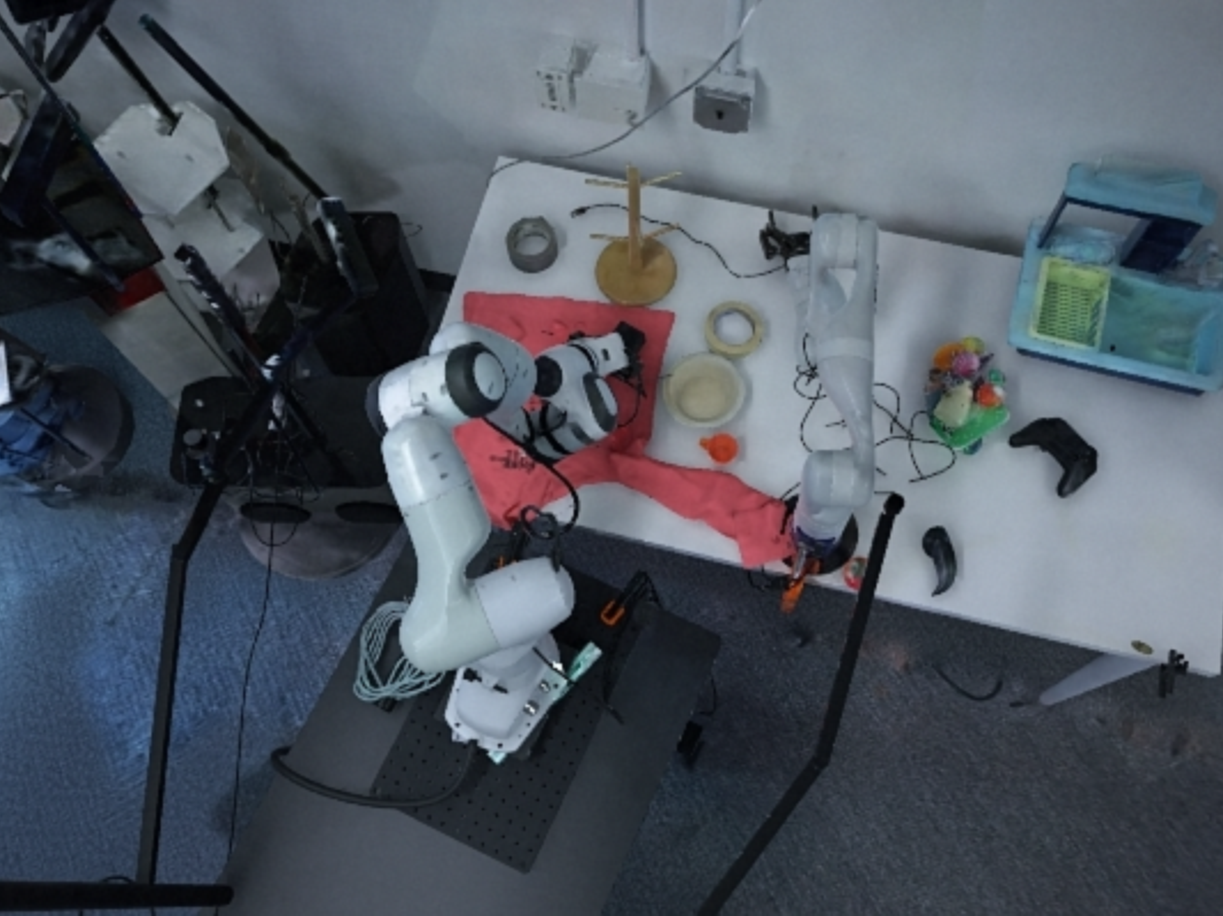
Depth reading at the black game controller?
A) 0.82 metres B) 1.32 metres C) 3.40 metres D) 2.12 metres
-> D)
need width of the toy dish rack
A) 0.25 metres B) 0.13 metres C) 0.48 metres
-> B)
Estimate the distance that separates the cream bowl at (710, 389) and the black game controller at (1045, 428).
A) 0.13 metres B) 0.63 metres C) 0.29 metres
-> B)
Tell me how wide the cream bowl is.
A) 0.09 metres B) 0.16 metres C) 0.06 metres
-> B)
